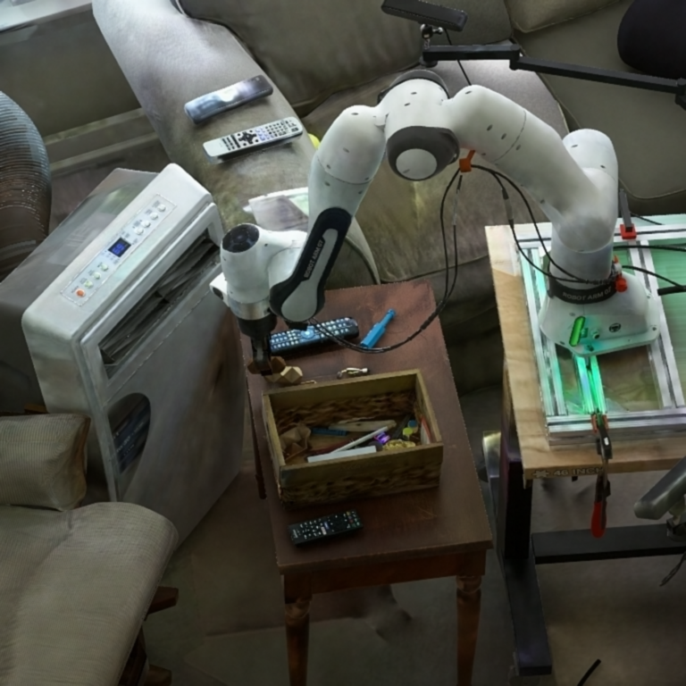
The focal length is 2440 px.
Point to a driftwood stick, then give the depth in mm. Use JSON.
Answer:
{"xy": [371, 426], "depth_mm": 4564}

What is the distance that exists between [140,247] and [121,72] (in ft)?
4.40

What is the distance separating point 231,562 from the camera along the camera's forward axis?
5.11m

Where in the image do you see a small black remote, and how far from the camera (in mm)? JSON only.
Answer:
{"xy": [340, 525], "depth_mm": 4415}

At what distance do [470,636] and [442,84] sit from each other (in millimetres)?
1108

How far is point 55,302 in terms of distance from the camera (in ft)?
14.68

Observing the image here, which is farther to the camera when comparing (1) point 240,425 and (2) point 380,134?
(1) point 240,425

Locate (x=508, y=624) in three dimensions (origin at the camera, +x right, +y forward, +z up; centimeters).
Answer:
(33.9, 498.6, -57.7)

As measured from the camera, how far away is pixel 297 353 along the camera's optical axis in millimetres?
4723

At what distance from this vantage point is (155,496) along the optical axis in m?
4.86

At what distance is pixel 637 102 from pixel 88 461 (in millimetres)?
1538

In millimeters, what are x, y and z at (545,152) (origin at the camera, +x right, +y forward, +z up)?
(344, 4140, 324)

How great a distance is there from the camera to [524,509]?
483.6 cm

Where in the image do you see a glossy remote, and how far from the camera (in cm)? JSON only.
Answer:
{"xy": [240, 90], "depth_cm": 500.9}

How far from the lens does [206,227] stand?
4680 millimetres

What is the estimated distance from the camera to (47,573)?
4.52 metres

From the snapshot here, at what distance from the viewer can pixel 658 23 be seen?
5.32 meters

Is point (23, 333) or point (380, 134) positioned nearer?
point (380, 134)

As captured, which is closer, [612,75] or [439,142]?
[439,142]

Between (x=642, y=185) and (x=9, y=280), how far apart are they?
1.44 meters
